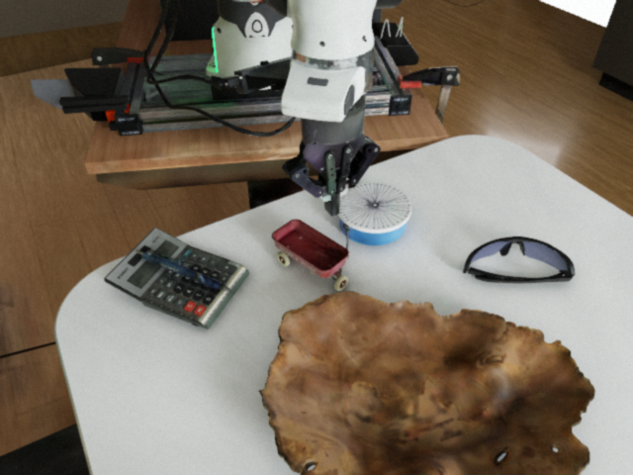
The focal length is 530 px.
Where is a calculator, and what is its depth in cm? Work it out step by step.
Position in the image: (180, 297)
Edges: (125, 256), (229, 300)
Size in the image = √((229 − 125)² + (300 − 256)²) = 113 px
Actual size ≈ 14.8 cm
Depth = focal length × actual size ÷ size in the image = 530 × 14.8 ÷ 113 = 69.4 cm
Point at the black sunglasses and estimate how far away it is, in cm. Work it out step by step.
Position in the image: (550, 256)
Edges: (466, 260), (570, 260)
Size in the image = 570 − 466 = 104 px
Actual size ≈ 12.7 cm
Depth = focal length × actual size ÷ size in the image = 530 × 12.7 ÷ 104 = 64.7 cm
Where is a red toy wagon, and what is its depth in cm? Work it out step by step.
Position in the image: (324, 259)
Edges: (281, 251), (349, 258)
Size in the image = √((349 − 281)² + (258 − 251)²) = 68 px
Actual size ≈ 8.8 cm
Depth = focal length × actual size ÷ size in the image = 530 × 8.8 ÷ 68 = 68.6 cm
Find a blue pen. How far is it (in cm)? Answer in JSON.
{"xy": [211, 282], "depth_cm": 65.2}
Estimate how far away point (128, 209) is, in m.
1.917
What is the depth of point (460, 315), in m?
0.584
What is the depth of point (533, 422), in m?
0.505
